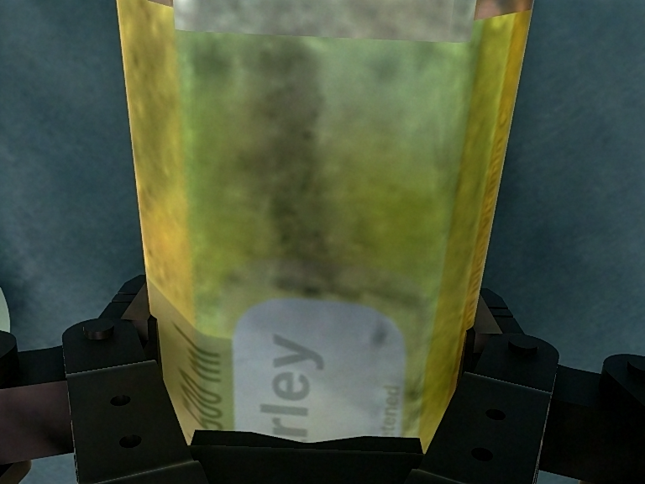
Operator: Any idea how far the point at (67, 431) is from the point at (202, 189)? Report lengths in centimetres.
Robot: 4.9 cm.
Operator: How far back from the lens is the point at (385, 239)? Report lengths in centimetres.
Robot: 9.9 cm.
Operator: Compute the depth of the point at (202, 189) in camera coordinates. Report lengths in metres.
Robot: 0.095 m.
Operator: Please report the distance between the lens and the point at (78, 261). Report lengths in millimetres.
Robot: 175 mm.
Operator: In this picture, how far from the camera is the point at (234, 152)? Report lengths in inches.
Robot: 3.6 in.
